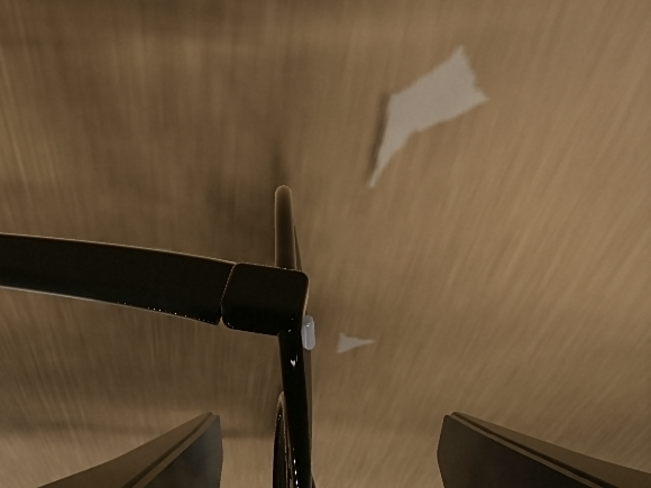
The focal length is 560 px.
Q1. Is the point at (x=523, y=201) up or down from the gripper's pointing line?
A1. Go up.

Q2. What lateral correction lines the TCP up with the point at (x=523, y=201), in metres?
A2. Close to 0.043 metres right.

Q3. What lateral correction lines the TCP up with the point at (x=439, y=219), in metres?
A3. Close to 0.026 metres right.

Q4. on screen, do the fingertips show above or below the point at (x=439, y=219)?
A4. The fingertips appear below the point at (x=439, y=219) in the image.

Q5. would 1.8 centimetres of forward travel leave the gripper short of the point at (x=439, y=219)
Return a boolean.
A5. true

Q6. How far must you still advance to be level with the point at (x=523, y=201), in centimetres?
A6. 4.0 centimetres along the approach axis.

